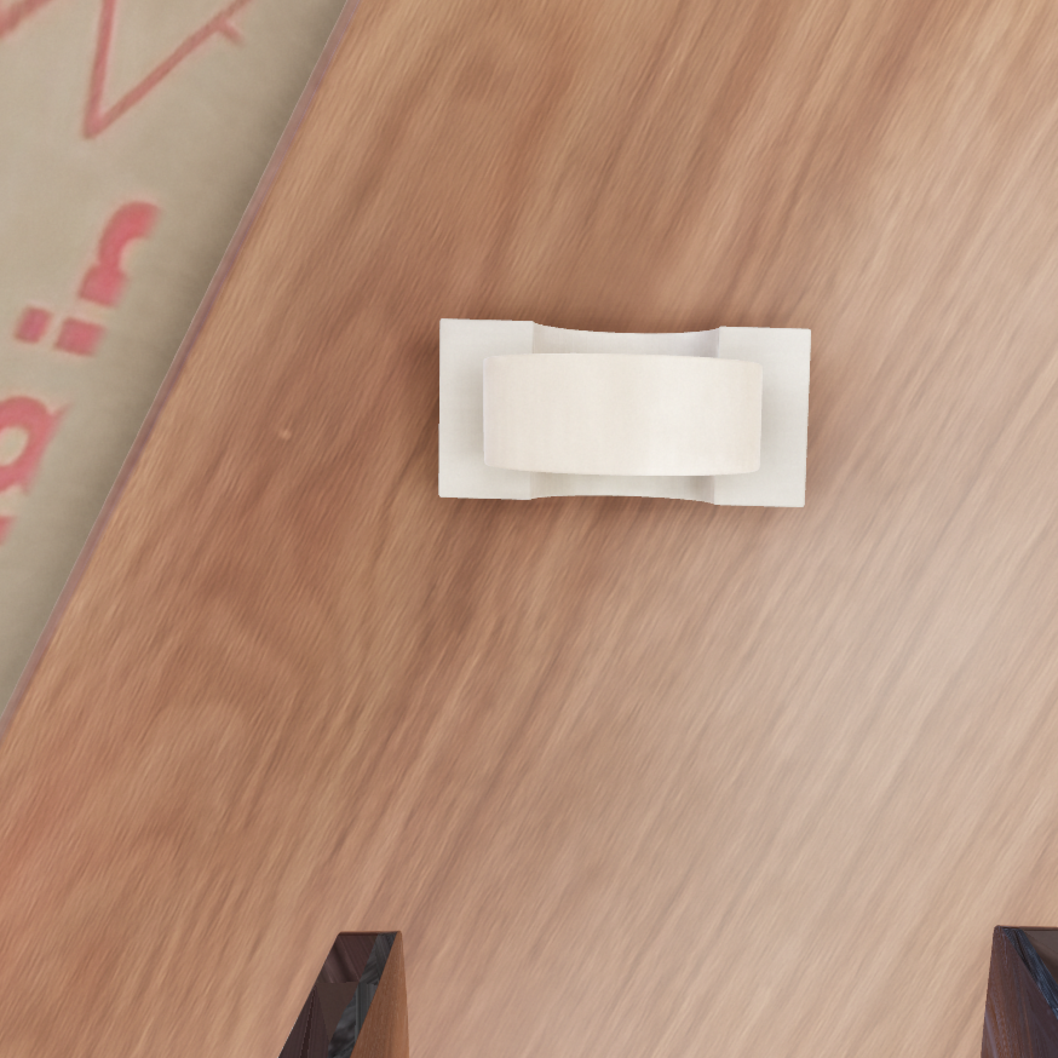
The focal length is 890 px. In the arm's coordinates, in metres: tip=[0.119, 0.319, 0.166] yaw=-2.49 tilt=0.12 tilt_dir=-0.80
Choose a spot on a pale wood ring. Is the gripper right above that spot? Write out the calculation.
Pale wood ring: at (585, 400)
Going straight down, the gripper lands at: (675, 754)
Gap right in the picture ≈ -0.013 m
Gap up in the picture ≈ 0.070 m
Picture right, in the arm's axes = (cos(yaw), sin(yaw)) = (cos(-2.49), sin(-2.49)) = (-0.795, -0.606)
Picture up, in the arm's axes = (-sin(yaw), cos(yaw)) = (0.606, -0.795)
Move = gap right × picture right + gap up × picture up = -0.013 × (-0.795, -0.606) + 0.070 × (0.606, -0.795) = (0.053, -0.048) m
New position = tip + move = (0.119, 0.319) + (0.053, -0.048) = (0.172, 0.271) m
Distance to move = √(0.053² + (-0.048)²) = 0.072 m
Lined up (within 0.02 m)? 0.072 ≥ 0.02, so no
